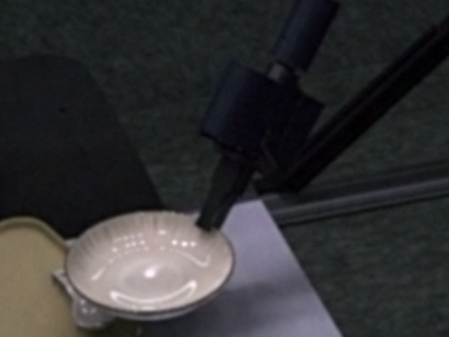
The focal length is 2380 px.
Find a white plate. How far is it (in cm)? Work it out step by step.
Pixel: (104, 268)
Edge pixels: (64, 265), (234, 265)
Span in the image = 234 − 64 = 170 px
Physical span ≈ 17.9 cm
Depth = focal length × physical span / span in the image = 2380 × 17.9 / 170 = 250.6 cm
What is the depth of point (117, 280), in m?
2.53
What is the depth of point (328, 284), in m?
3.62
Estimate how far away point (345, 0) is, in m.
4.32
